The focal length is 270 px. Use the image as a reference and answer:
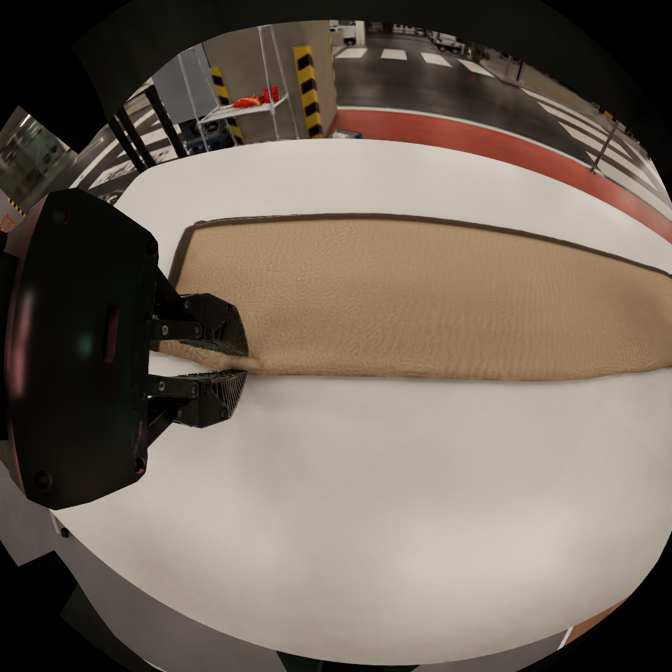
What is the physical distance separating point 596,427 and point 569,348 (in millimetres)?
82

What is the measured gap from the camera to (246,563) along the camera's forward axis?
146 millimetres

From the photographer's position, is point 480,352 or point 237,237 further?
point 237,237

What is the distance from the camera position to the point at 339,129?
1.53 m

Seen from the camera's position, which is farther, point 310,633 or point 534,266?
point 534,266

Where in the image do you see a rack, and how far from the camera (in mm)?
(228, 111), 1221 mm

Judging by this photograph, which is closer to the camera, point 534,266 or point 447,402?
point 447,402

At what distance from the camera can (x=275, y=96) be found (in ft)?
3.84

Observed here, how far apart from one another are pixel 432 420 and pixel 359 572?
12.5 centimetres

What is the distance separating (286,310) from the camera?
21.4cm

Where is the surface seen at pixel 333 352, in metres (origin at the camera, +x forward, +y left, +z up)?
(0.199, 0.002, -0.012)

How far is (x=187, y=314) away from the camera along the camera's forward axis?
4.42 inches

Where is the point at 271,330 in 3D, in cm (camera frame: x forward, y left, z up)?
(20.8, 5.1, 0.4)

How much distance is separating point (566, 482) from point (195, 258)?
41.1 cm

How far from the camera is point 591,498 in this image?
132mm

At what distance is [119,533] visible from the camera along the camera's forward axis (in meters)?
0.15

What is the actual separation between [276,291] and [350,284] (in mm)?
62

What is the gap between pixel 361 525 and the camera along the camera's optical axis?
15.5 cm
